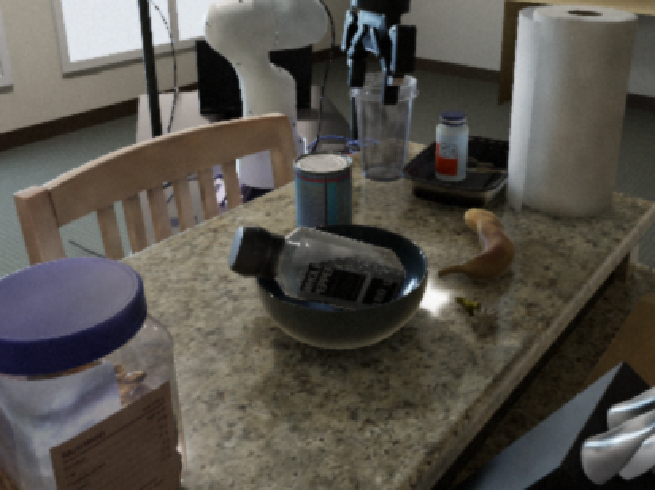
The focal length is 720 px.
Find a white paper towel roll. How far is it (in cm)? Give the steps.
Position in the image: (560, 67)
Endpoints: (562, 216), (578, 5)
Size in the image = sqrt((578 - 562)^2 + (216 - 5)^2) = 212 px
Actual size ≈ 30.2 cm
Depth = focal length * actual size / size in the image = 720 * 30.2 / 212 = 102.6 cm
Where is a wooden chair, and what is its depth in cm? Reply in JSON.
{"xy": [80, 192], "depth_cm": 96.6}
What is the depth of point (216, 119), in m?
2.141
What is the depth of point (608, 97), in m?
0.970
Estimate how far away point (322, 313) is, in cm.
67.4
